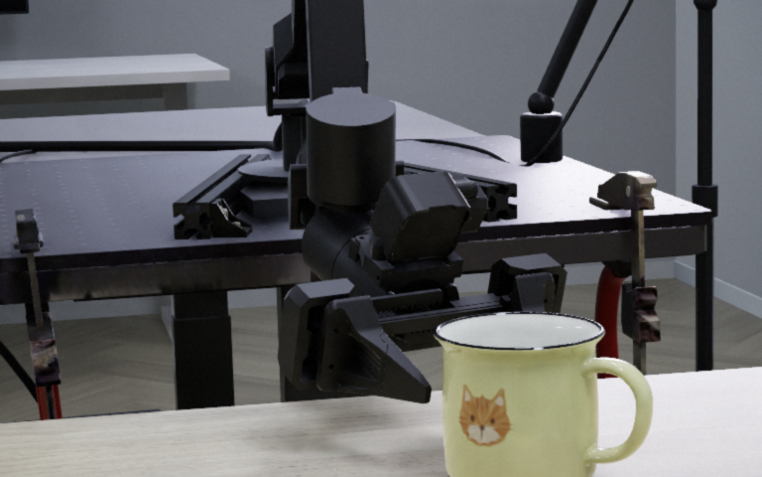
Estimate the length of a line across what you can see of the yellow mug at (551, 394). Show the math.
Real size ≈ 11.5 cm
Endpoints: (442, 394), (651, 394)
Size in the image = 651 - 442 = 209 px
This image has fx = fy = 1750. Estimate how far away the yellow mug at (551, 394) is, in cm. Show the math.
Depth = focal length × real size / size in the image = 1750 × 11.5 / 209 = 96.3 cm
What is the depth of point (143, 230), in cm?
146.2
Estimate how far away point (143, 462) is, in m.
1.049
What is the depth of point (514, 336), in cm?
102.5
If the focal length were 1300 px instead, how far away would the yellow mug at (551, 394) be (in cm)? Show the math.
Depth = focal length × real size / size in the image = 1300 × 11.5 / 209 = 71.5 cm
